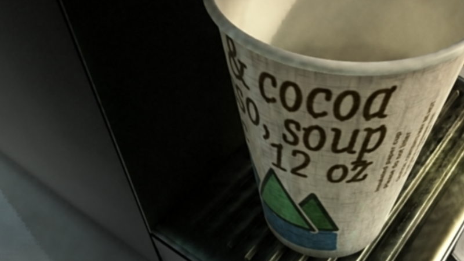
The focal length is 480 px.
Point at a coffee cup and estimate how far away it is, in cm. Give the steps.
Pixel: (343, 115)
Edges: (204, 3), (431, 128)
Apparent size = sqrt((431 - 204)^2 + (128 - 3)^2) = 259 px
Actual size: about 7.9 cm
Depth = focal length * actual size / apparent size = 480 * 7.9 / 259 = 14.6 cm
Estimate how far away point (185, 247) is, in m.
0.221
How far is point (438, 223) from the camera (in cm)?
22.7
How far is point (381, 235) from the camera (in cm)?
22.5
